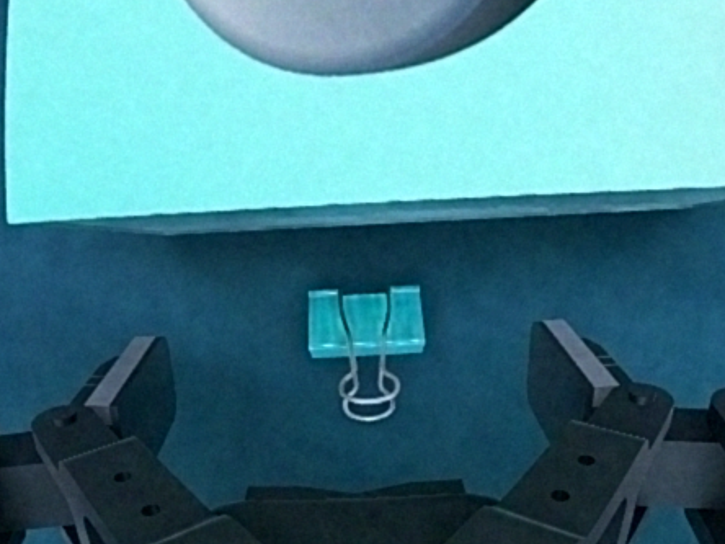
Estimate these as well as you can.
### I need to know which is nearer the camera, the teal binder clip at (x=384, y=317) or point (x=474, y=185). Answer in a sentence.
Comparing how far the teal binder clip at (x=384, y=317) and point (x=474, y=185) are from the camera, the nearer is point (x=474, y=185).

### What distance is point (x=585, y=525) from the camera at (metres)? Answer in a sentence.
The depth of point (x=585, y=525) is 0.067 m.

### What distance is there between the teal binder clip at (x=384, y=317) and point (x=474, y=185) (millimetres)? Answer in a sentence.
The teal binder clip at (x=384, y=317) and point (x=474, y=185) sit about 84 mm from each other.

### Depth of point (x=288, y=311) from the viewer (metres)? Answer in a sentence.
The camera sees point (x=288, y=311) at a depth of 0.186 m.

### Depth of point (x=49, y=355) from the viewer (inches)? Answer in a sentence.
Looking through the camera, point (x=49, y=355) is about 7.3 in away.

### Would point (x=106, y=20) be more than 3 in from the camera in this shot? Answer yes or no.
Yes

